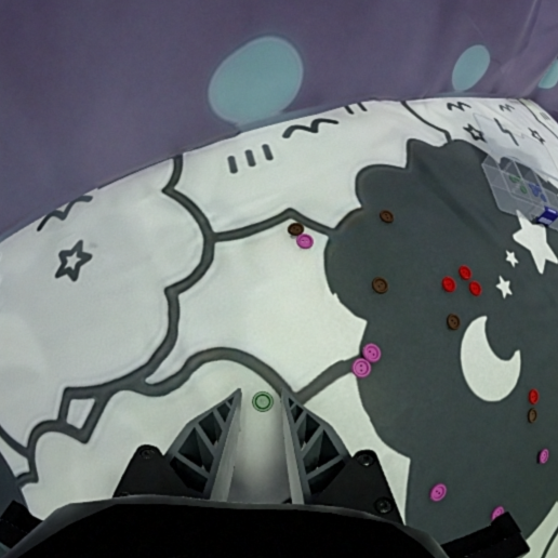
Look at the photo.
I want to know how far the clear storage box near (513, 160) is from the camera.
22.1cm
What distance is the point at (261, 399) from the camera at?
14.8cm
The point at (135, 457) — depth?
6.6cm
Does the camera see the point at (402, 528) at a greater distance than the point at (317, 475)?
no
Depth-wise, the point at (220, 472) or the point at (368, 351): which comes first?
the point at (220, 472)
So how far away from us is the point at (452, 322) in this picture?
16.9cm
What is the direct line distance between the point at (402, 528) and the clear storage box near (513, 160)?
34.5cm
